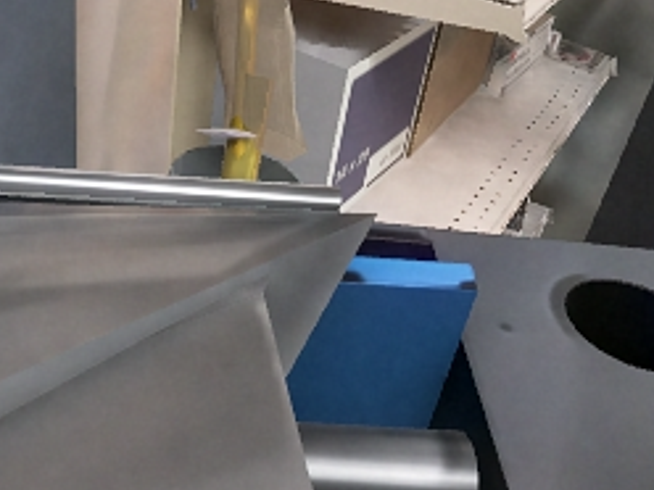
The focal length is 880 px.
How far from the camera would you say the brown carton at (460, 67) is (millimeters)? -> 1367 millimetres
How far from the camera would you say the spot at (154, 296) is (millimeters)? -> 292 millimetres
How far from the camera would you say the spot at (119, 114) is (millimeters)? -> 930 millimetres
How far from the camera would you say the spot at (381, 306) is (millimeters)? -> 483 millimetres
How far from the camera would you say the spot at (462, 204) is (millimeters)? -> 1240 millimetres
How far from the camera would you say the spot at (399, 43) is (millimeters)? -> 1088 millimetres
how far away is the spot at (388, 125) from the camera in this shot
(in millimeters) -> 1182 millimetres
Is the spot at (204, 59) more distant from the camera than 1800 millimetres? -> No
